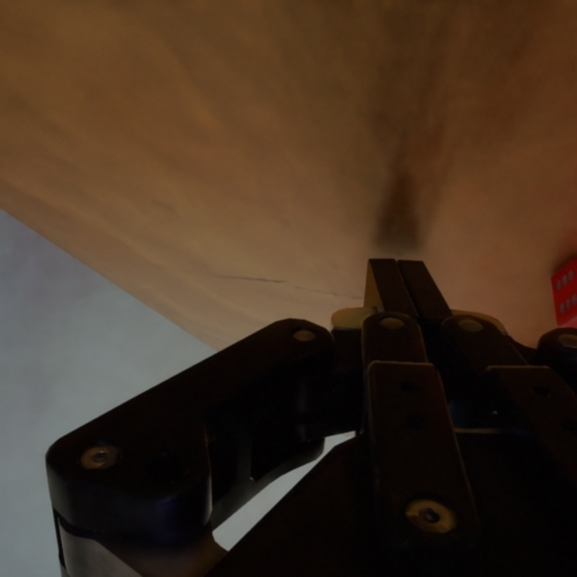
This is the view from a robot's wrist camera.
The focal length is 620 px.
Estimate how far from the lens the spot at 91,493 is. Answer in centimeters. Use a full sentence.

Seen from the camera, the spot at 91,493 lies at a depth of 8.1 centimeters.

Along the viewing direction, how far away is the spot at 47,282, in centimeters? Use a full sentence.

From where the picture was taken, the spot at 47,282 is about 72.8 centimeters away.

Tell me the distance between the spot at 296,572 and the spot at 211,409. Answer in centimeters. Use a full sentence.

The spot at 296,572 and the spot at 211,409 are 3.2 centimeters apart.

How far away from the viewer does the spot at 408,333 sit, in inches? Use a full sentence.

In camera coordinates, the spot at 408,333 has a depth of 4.8 inches.

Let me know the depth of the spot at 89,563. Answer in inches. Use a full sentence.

The spot at 89,563 has a depth from the camera of 3.4 inches.

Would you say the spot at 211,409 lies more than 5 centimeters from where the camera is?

Yes.

